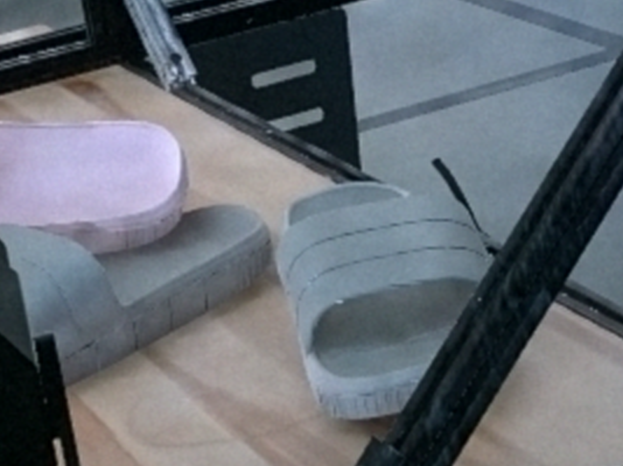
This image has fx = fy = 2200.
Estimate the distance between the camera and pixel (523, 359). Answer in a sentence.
The camera is 102.9 cm from pixel (523, 359).
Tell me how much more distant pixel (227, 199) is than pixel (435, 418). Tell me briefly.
About 50.9 cm.
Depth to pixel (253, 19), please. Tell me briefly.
About 168.5 cm.
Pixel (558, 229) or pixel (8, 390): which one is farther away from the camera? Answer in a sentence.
It would be pixel (558, 229).
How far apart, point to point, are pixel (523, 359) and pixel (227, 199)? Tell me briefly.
Estimated: 33.0 cm.
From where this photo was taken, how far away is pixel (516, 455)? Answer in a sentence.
It's about 93.8 cm away.
